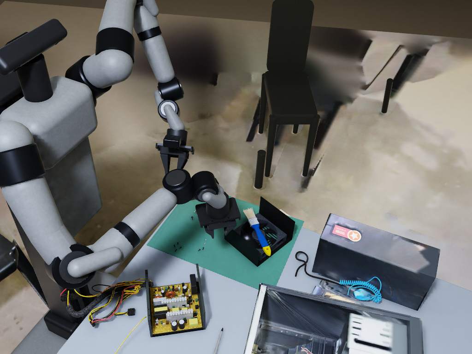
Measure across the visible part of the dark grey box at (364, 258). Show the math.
Physical size ≈ 29.9 cm
Opposite edges: (318, 243), (433, 281)
Size in pixels = √((433 − 318)² + (281 − 243)²) = 121 px
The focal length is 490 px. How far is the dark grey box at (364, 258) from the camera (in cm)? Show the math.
Distance from the camera = focal length × physical size ÷ size in pixels = 490 × 29.9 ÷ 121 = 121.1 cm
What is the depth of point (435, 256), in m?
1.264
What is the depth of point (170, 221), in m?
1.519
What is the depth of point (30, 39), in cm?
95.9
